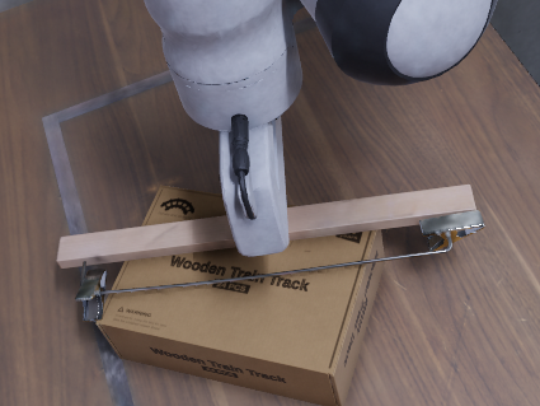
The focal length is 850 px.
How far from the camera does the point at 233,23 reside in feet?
1.656

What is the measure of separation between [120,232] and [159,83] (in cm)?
27.4

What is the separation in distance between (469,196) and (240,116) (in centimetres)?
22.9

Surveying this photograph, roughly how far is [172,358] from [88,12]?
1.727 ft

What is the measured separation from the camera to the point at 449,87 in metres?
0.874

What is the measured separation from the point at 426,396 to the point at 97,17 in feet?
2.064

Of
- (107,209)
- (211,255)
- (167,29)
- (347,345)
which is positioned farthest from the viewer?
(107,209)

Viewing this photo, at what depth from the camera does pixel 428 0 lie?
439 millimetres

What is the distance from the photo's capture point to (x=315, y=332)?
654 millimetres

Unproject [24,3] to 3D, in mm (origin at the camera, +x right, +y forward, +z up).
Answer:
(-315, 1092, 256)

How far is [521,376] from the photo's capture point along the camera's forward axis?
676 millimetres

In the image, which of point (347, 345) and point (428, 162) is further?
point (428, 162)

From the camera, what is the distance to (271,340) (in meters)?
0.657

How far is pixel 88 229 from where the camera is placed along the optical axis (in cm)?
84.5

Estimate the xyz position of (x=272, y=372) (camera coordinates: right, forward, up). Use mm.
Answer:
(2, 662, -132)

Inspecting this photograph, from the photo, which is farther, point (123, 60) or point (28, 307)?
point (123, 60)

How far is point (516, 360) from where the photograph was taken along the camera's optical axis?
2.244 feet
